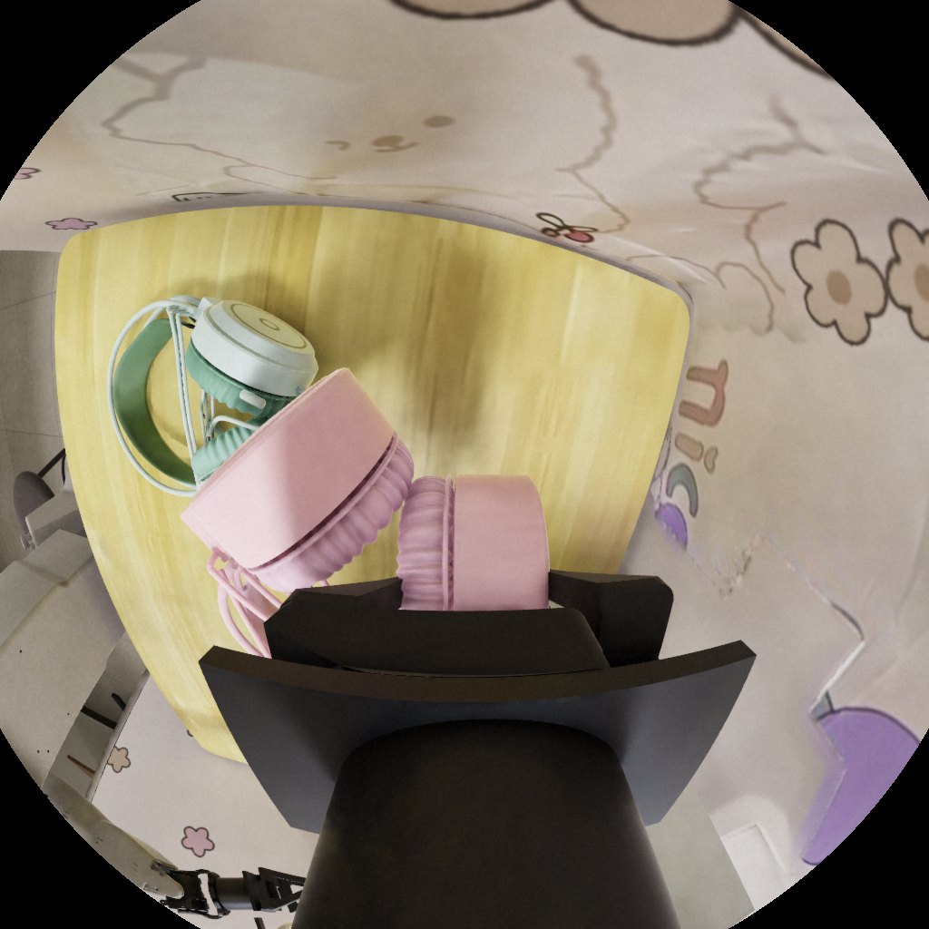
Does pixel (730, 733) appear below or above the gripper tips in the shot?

Pixel (730, 733) appears below the gripper tips in the shot.

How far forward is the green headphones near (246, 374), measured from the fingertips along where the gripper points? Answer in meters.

About 0.052 m, forward only.

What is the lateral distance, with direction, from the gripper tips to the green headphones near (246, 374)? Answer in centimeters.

It's 13.4 cm to the left.

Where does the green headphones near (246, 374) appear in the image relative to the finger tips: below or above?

The green headphones near (246, 374) appears above the finger tips in the image.

